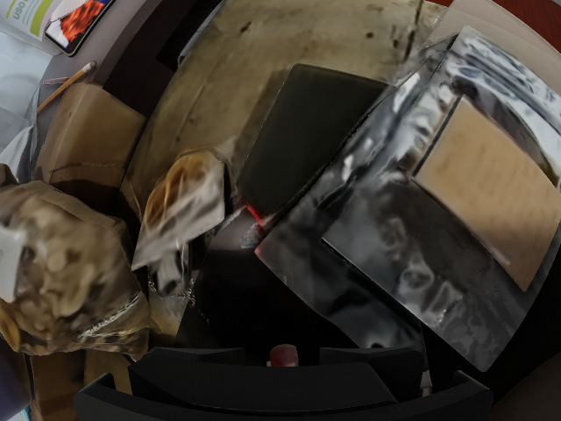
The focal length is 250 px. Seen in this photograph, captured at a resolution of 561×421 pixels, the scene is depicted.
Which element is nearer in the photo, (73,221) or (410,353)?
(410,353)

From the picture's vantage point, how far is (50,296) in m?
0.11

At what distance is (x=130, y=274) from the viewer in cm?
18.0

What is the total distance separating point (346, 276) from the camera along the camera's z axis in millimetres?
139

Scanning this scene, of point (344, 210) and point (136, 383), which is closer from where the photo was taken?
point (136, 383)

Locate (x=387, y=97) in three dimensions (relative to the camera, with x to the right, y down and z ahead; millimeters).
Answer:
(74, -78, 151)

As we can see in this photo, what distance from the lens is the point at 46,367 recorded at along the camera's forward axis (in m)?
0.18

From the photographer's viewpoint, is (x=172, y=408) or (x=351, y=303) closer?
(x=172, y=408)

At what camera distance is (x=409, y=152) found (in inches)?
5.44

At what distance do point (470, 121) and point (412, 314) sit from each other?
12.6cm

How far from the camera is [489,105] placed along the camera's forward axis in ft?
0.40

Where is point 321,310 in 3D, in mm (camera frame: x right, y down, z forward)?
(23, 57, 136)

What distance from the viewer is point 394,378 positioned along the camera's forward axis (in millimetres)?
61

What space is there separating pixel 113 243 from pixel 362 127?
0.20 metres

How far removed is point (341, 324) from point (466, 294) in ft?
0.26

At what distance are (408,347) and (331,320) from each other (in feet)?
0.25

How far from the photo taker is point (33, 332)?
0.326 ft
